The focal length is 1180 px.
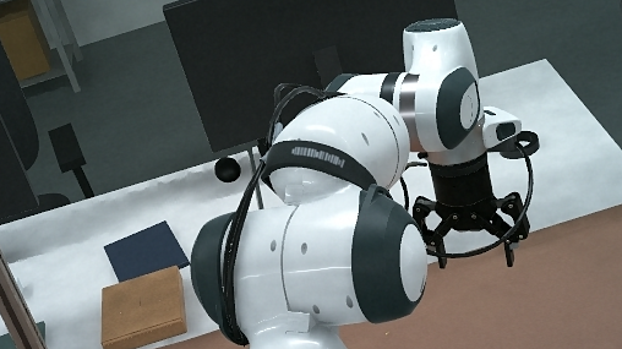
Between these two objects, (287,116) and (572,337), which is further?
(287,116)

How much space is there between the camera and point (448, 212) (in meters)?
1.559

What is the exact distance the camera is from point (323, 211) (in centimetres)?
104.3

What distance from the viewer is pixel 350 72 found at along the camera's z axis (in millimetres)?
2580

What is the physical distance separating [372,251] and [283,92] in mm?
1601

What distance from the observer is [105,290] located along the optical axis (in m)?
2.418

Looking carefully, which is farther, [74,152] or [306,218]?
[74,152]

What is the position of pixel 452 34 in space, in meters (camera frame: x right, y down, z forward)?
(0.169, -0.167, 1.415)

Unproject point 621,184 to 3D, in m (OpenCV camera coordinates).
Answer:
(0.612, 0.019, 2.322)

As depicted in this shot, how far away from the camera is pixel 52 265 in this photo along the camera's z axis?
2652mm

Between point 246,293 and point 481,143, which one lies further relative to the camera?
point 481,143

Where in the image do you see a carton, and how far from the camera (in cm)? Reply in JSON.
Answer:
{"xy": [125, 316], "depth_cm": 231.3}

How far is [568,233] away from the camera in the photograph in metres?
2.215

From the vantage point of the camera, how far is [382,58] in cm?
257.6

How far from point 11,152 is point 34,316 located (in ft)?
1.172

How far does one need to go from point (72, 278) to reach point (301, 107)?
2.042ft

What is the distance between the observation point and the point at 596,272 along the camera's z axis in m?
2.088

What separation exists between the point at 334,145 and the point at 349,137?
2.0cm
